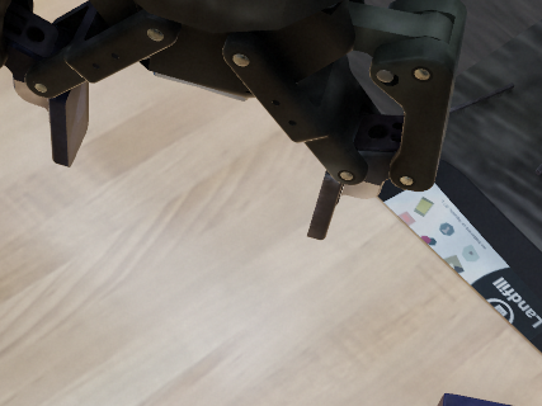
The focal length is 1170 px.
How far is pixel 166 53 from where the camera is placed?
34.5cm

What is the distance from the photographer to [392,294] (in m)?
0.58

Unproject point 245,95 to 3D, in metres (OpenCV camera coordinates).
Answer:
(-0.008, -0.032, 0.351)

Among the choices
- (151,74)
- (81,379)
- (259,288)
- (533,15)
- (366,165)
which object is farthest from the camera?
(533,15)

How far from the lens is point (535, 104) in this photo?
2.01 m

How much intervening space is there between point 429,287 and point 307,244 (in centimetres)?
6.5

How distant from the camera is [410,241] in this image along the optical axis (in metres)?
0.60

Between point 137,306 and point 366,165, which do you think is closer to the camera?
point 366,165

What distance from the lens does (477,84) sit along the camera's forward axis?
2.02m

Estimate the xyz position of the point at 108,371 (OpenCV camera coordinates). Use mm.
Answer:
(-74, 77, 536)

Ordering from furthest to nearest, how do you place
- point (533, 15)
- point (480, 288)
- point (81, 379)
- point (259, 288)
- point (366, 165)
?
point (533, 15)
point (480, 288)
point (259, 288)
point (81, 379)
point (366, 165)

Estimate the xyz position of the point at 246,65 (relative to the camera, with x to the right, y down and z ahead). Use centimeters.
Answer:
(-0.7, -3.9, 32.9)

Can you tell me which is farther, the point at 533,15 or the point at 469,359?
the point at 533,15

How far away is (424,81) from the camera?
1.054 feet

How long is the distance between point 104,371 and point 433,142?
0.817 feet

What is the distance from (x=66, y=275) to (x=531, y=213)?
1.41 m

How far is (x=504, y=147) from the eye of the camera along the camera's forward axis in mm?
1948

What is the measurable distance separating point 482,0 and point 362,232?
64.08 inches

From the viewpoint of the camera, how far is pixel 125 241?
0.58 m

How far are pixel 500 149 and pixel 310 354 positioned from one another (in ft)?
4.75

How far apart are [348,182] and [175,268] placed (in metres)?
0.22

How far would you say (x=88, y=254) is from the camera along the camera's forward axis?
1.870ft

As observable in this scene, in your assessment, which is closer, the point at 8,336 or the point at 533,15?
the point at 8,336
